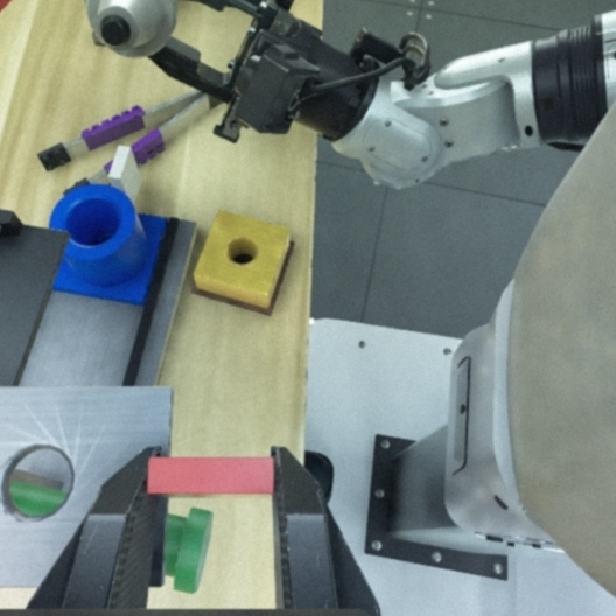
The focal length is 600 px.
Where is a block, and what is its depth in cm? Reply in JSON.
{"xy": [226, 257], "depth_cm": 37.1}
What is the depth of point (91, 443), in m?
0.14
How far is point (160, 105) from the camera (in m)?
0.43
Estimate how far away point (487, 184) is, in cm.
127.4
